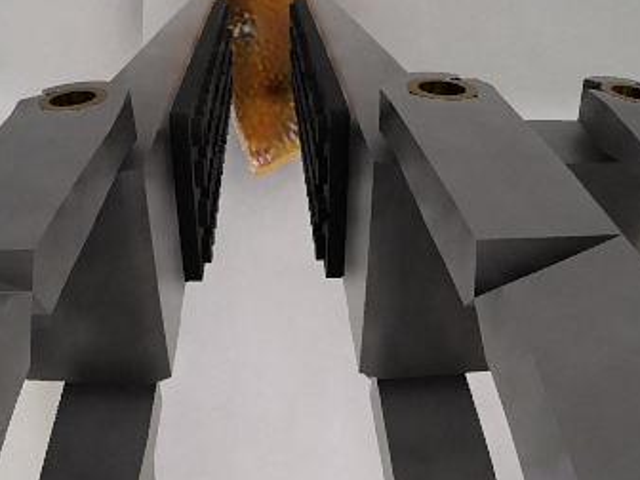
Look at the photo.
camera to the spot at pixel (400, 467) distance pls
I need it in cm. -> ~5 cm
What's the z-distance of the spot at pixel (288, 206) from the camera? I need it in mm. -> ~146 mm
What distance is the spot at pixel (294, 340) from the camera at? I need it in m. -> ~0.14 m
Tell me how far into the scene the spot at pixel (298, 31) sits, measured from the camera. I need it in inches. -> ~4 in
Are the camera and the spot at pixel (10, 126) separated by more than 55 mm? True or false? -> false
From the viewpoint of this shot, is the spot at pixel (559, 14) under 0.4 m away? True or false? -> true
